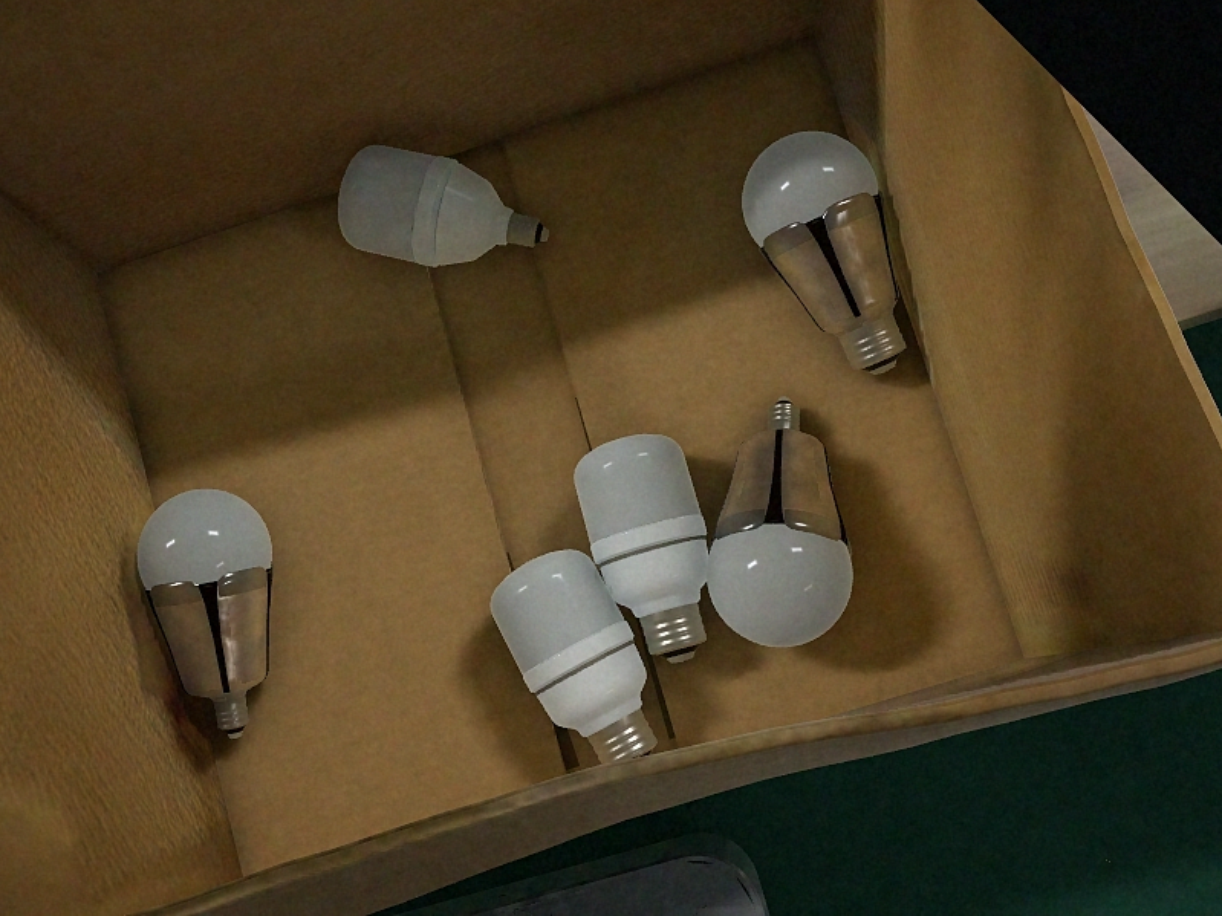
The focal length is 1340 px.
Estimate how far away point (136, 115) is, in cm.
54.1
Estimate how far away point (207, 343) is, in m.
0.652
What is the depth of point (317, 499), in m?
0.627
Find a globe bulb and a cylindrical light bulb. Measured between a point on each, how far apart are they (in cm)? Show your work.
Globe bulb: pixel (184, 575), depth ≈ 57.1 cm
Cylindrical light bulb: pixel (583, 695), depth ≈ 54.9 cm
Difference in the image plane ≈ 17.5 cm
Depth difference = 57.1 - 54.9 = 2.2 cm
Straight-line distance = sqrt(difference in the image plane^2 + depth difference^2) = sqrt(17.5^2 + 2.2^2) = 17.6 cm
